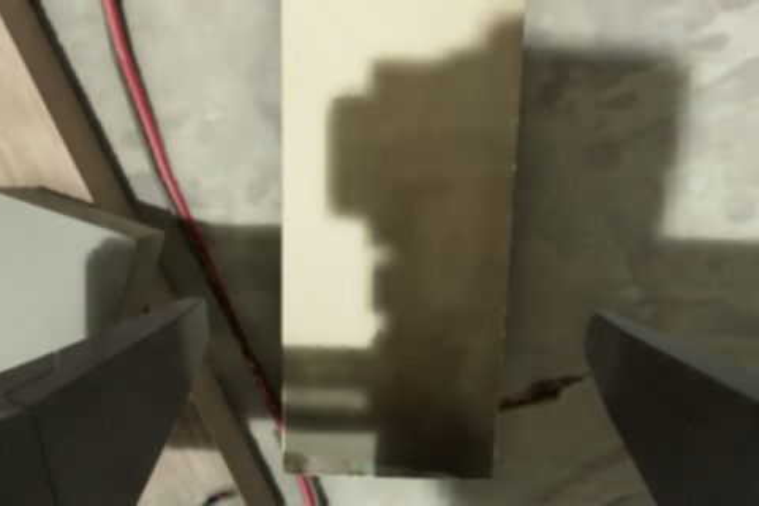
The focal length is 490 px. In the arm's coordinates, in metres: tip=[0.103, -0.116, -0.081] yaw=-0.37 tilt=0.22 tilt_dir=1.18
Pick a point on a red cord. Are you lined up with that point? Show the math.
Red cord: pixel (200, 252)
Going straight down, the gripper lands at: (391, 306)
Error right in the picture ≈ -0.061 m
Error up in the picture ≈ 0.008 m
Picture right, in the arm's axes = (cos(yaw), sin(yaw)) = (cos(-0.37), sin(-0.37)) = (0.932, -0.362)
Picture up, in the arm's axes = (-sin(yaw), cos(yaw)) = (0.362, 0.932)
Move = error right * picture right + error up * picture up = -0.061 * (0.932, -0.362) + 0.008 * (0.362, 0.932) = (-0.054, 0.030) m
Goal = tip + move = (0.103, -0.116) + (-0.054, 0.030) = (0.049, -0.086) m
Distance to move = sqrt((-0.054)^2 + 0.030^2) = 0.062 m
Lined up (within 0.02 m)? 0.062 >= 0.02, so no
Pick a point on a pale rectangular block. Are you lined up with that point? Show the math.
Pale rectangular block: pixel (375, 92)
Going straight down, the gripper lands at: (391, 306)
Error right in the picture ≈ -0.006 m
Error up in the picture ≈ 0.054 m
Picture right, in the arm's axes = (cos(yaw), sin(yaw)) = (cos(-0.37), sin(-0.37)) = (0.932, -0.362)
Picture up, in the arm's axes = (-sin(yaw), cos(yaw)) = (0.362, 0.932)
Move = error right * picture right + error up * picture up = -0.006 * (0.932, -0.362) + 0.054 * (0.362, 0.932) = (0.014, 0.053) m
Goal = tip + move = (0.103, -0.116) + (0.014, 0.053) = (0.117, -0.063) m
Distance to move = sqrt(0.014^2 + 0.053^2) = 0.055 m
Lined up (within 0.02 m)? 0.055 >= 0.02, so no
